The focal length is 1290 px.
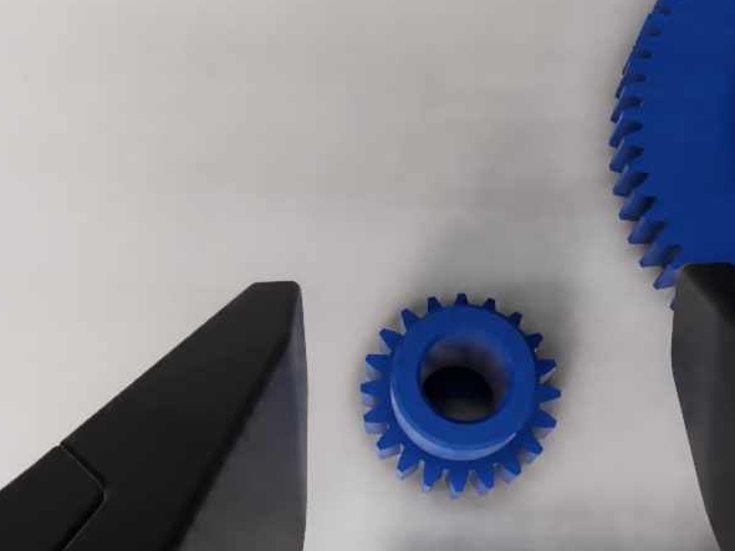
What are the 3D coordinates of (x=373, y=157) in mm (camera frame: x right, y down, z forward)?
(1, -15, 161)

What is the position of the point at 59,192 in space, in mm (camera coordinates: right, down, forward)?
(-39, -10, 161)

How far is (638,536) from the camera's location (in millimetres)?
149

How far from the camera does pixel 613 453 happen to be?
0.497ft

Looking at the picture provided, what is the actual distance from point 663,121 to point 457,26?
0.100 feet

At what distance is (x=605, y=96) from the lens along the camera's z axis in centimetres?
16.2

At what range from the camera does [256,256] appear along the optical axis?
158mm

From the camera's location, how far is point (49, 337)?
156 millimetres

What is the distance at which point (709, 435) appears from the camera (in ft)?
0.33

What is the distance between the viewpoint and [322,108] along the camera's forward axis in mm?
163

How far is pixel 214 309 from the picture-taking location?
157mm

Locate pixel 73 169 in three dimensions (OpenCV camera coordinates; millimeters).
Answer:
(-37, -13, 161)

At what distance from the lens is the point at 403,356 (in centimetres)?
13.4

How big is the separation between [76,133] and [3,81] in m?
0.01
